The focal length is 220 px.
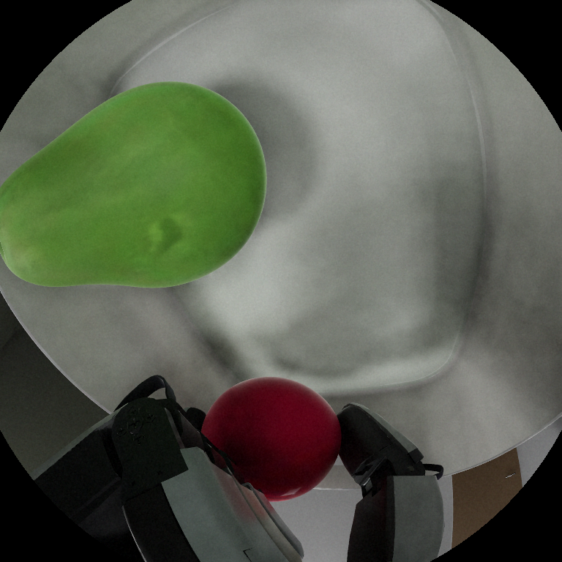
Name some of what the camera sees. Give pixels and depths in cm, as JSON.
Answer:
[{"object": "green pear", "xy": [200, 178], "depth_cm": 4.3}]

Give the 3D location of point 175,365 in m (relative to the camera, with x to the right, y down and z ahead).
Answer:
(-0.072, 0.058, 0.130)

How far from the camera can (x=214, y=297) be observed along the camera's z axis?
0.432 feet

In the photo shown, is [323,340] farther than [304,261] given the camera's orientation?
Yes

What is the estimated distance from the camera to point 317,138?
0.240 feet

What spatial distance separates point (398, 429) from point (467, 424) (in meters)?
0.06

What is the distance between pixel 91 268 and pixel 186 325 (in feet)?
0.38

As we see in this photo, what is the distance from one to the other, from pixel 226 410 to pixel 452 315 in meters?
0.14

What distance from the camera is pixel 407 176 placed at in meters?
0.07

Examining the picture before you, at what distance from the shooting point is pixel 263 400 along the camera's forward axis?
0.08 meters

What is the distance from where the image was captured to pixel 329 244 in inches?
3.88

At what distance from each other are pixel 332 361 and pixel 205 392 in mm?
101

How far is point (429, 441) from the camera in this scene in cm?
10.7

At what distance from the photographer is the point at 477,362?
0.09 metres

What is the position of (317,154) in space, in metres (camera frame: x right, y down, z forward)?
(0.015, -0.051, 0.077)

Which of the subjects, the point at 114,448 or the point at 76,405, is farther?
the point at 76,405

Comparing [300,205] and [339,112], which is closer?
[339,112]

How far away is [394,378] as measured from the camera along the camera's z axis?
0.492 ft
